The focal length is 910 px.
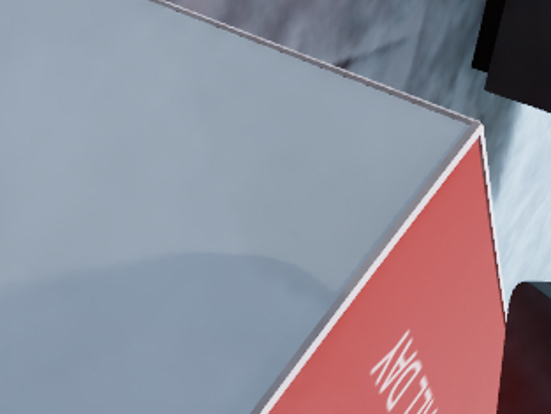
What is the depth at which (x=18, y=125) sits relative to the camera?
0.148 m

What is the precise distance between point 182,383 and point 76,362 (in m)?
0.016

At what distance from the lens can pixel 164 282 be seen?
0.407ft

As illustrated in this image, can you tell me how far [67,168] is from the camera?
0.460 ft

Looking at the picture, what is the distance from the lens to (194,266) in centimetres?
12.4

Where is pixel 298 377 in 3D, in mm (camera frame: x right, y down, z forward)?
(3, 22, 116)

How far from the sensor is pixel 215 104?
138 millimetres

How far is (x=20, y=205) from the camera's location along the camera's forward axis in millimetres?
139

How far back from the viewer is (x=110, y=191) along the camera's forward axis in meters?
0.135

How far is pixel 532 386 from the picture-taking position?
8.8 cm

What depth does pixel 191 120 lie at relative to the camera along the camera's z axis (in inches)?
5.43

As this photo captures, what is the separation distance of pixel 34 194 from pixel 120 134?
0.054 feet

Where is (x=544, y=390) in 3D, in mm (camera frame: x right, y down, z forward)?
(24, 16, 86)

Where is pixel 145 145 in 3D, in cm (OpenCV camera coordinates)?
(-2.0, -0.9, 13.8)

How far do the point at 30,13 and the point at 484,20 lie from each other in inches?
15.49
